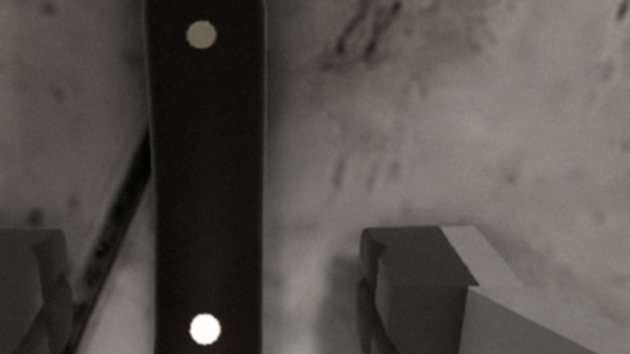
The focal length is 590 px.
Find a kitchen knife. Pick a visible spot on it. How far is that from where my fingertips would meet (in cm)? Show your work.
Where the fingertips would meet: at (214, 266), depth ~ 8.5 cm
Kitchen knife: at (192, 232), depth ~ 8.0 cm
Forward = object depth - fingertip depth = 8.0 - 8.5 = -0.5 cm
Right of the fingertips ~ -0.3 cm
Down from the fingertips ~ -0.6 cm
Total distance = sqrt(forward**2 + right**2 + down**2) = sqrt((-0.5)**2 + (-0.3)**2 + (-0.6)**2) = 0.8 cm
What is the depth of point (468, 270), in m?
0.067
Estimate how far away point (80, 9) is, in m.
0.096
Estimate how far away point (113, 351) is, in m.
0.089
